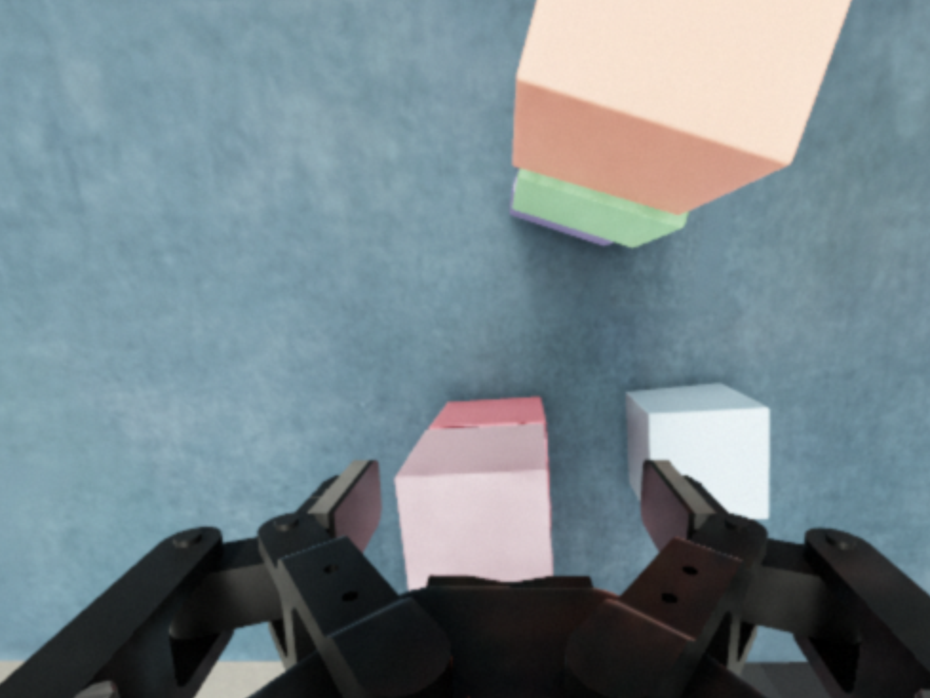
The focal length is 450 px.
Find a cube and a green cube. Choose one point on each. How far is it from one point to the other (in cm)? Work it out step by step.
Cube: at (476, 409), depth ~ 30.6 cm
Green cube: at (539, 193), depth ~ 19.1 cm
Gap across the image ~ 10.8 cm
Depth gap = 30.6 - 19.1 = 11.5 cm
Total distance = sqrt(gap across the image**2 + depth gap**2) = sqrt(10.8**2 + 11.5**2) = 15.8 cm
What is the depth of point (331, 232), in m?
0.319
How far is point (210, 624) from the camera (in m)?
0.095
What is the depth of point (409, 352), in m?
0.332
